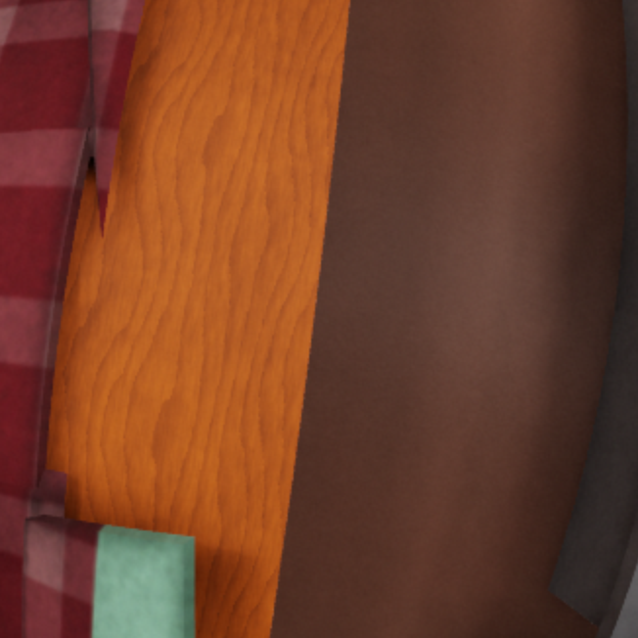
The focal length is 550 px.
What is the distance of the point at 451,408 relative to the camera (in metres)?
0.210

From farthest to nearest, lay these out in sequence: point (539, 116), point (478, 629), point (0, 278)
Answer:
point (539, 116)
point (478, 629)
point (0, 278)

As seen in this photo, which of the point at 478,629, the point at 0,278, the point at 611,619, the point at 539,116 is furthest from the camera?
the point at 539,116

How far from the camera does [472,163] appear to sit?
8.79 inches

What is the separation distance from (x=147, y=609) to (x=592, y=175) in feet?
0.802

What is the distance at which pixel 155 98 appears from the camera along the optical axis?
117 mm

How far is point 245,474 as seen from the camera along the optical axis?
10.8cm

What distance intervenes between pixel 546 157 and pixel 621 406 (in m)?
0.112

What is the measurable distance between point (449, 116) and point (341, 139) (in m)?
0.050

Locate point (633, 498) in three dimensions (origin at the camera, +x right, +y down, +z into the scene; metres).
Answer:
(0.117, 0.062, 0.171)

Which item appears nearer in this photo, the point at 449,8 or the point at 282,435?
the point at 282,435

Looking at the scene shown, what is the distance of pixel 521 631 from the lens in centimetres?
20.1

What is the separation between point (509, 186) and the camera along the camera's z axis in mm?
223

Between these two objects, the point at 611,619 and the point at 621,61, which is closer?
the point at 611,619

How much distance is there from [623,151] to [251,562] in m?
0.246

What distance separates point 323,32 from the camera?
0.122 meters

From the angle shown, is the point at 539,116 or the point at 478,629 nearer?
the point at 478,629

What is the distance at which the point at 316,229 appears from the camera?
11.6 centimetres

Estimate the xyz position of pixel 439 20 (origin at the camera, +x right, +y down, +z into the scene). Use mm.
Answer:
(59, -143, 232)

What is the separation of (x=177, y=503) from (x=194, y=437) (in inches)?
0.58

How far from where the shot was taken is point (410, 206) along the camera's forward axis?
218 mm

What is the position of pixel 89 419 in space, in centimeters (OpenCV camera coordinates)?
(-4.9, 2.1, 10.7)

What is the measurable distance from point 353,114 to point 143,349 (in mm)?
154
